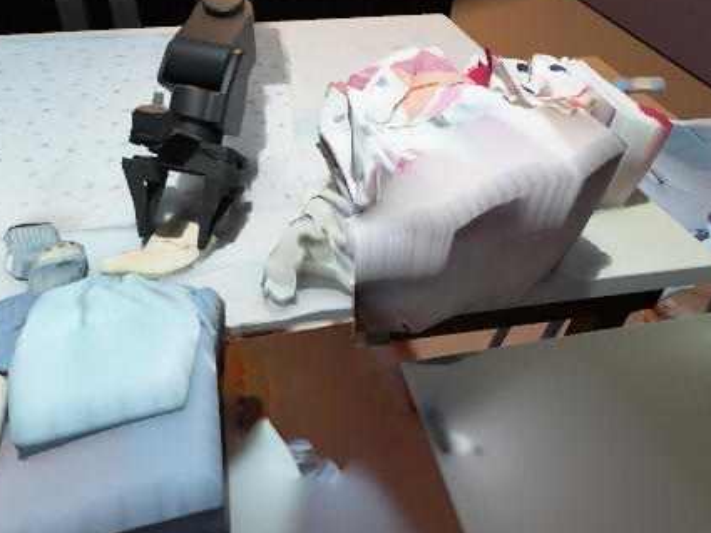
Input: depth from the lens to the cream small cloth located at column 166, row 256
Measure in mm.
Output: Maybe 578 millimeters.
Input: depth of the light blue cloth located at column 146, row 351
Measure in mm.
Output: Maybe 420 millimeters.
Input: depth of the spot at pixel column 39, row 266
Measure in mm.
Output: Maybe 535 millimeters.
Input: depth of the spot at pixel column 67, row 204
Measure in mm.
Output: Maybe 649 millimeters.
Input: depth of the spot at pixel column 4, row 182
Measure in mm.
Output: Maybe 670 millimeters.
